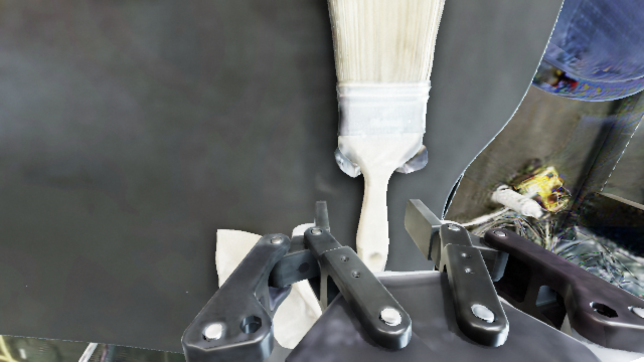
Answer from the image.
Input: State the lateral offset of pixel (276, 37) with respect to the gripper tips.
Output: Left: 5.6 centimetres
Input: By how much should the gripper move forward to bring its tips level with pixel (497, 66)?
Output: About 2.1 centimetres
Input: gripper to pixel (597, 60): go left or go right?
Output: Right
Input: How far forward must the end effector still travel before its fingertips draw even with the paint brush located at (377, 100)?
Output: About 0.8 centimetres
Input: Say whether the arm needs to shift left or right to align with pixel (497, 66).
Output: Right
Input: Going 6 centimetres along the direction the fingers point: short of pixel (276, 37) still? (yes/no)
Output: No
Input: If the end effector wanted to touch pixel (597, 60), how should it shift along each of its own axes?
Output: Right: 35.0 centimetres, up: 11.7 centimetres, forward: 20.9 centimetres
